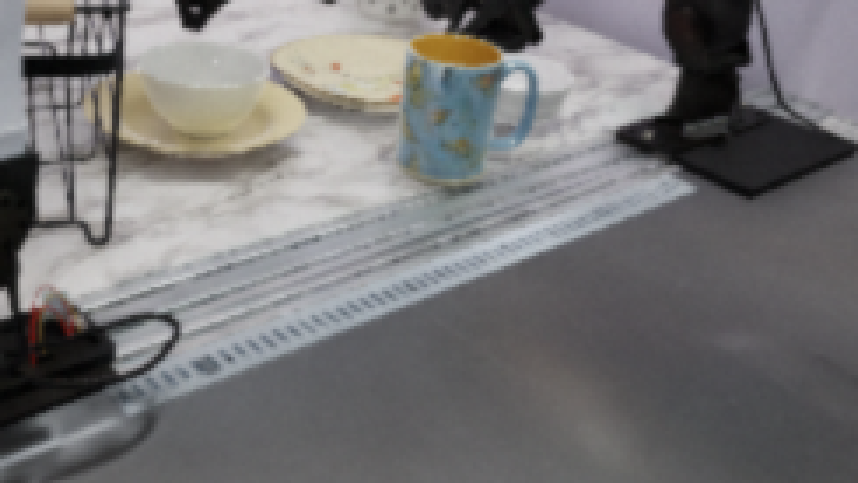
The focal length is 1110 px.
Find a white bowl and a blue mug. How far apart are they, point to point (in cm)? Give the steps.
White bowl: at (229, 75), depth ≈ 104.7 cm
Blue mug: at (450, 138), depth ≈ 96.0 cm
Offset in the image plane ≈ 21.7 cm
Depth offset = 104.7 − 96.0 = 8.7 cm
Distance = √(offset in the image plane² + depth offset²) = √(21.7² + 8.7²) = 23.4 cm
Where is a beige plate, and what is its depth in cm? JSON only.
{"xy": [379, 64], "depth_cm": 122.0}
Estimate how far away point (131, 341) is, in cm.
73.0
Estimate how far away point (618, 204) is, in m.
1.003
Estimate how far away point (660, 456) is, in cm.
69.0
